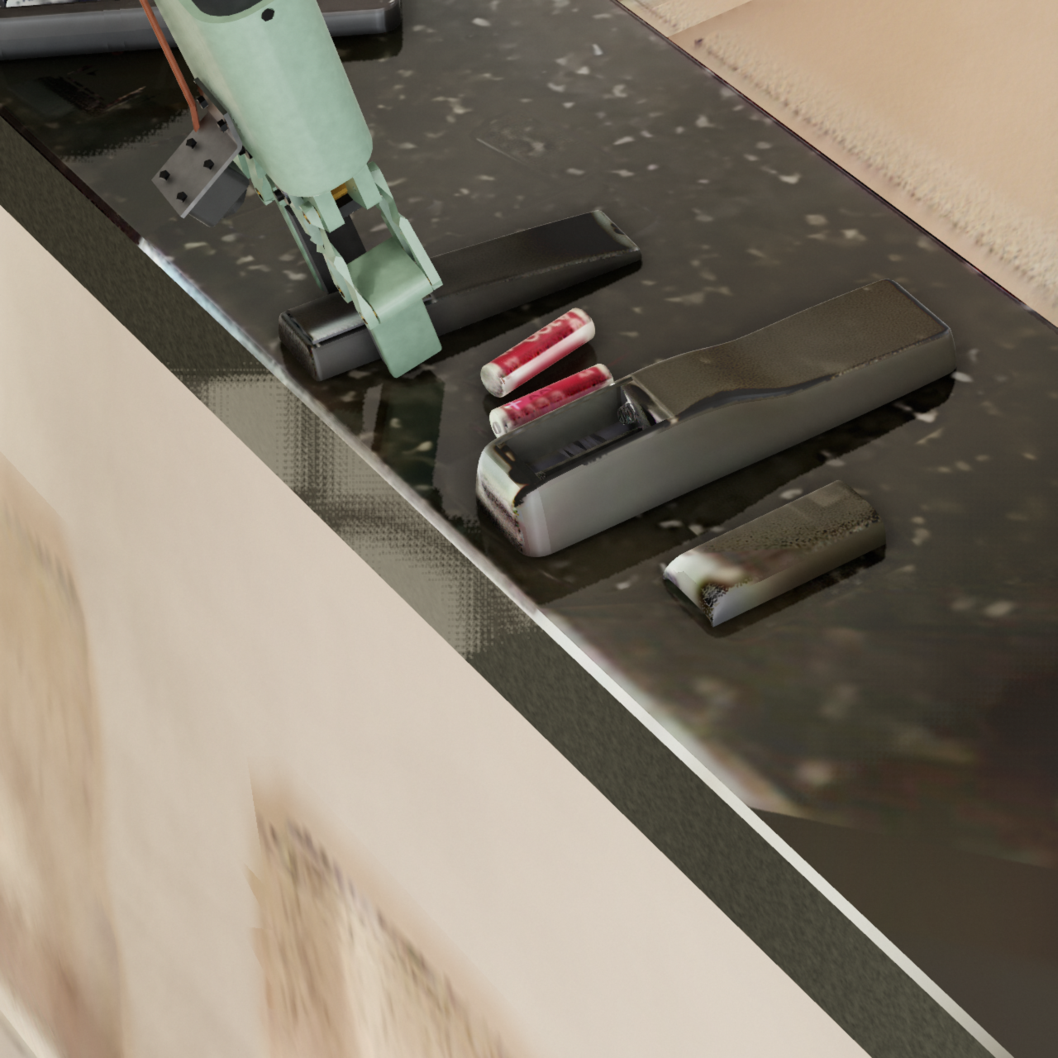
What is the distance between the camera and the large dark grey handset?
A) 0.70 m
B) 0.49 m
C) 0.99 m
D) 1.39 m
D)
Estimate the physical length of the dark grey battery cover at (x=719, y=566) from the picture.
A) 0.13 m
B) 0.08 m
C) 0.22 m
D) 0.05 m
B)
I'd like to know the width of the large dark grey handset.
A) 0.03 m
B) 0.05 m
B)
